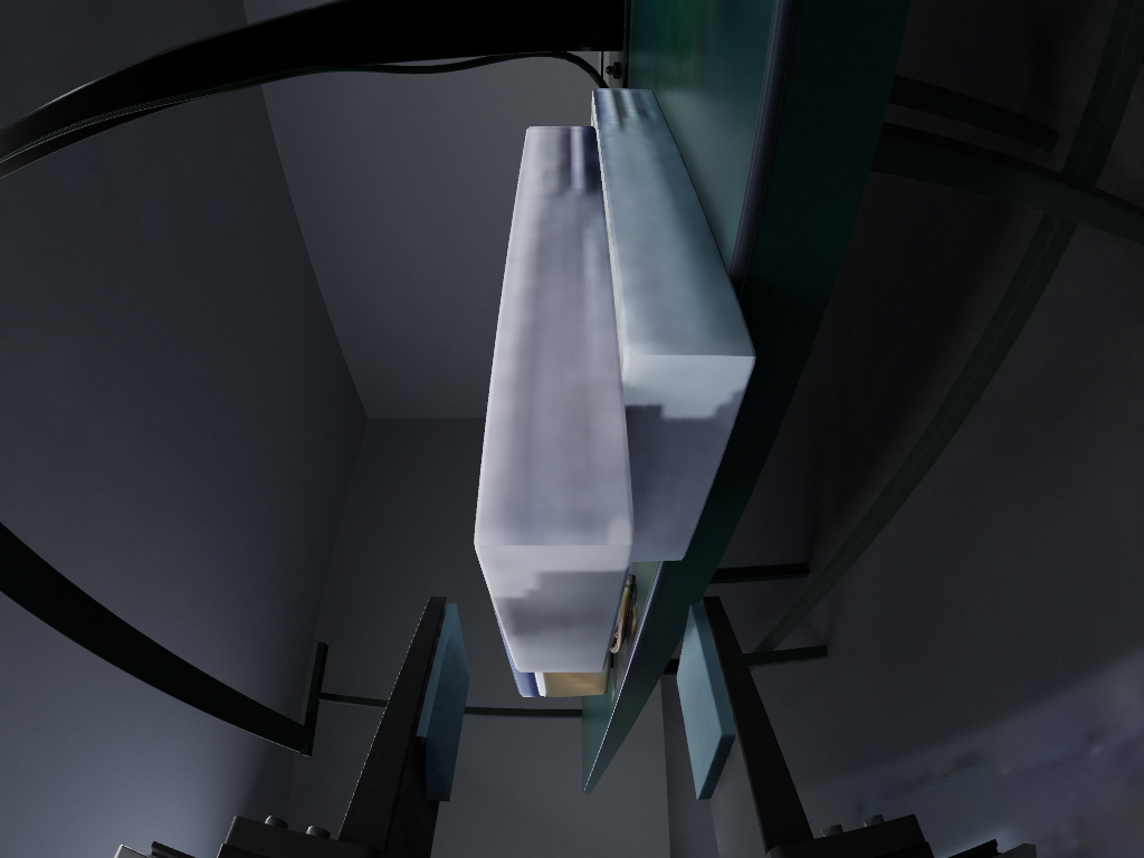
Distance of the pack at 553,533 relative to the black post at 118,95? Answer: 0.560m
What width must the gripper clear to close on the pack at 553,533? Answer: 0.030m
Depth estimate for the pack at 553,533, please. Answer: 0.102m
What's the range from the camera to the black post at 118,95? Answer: 0.320m
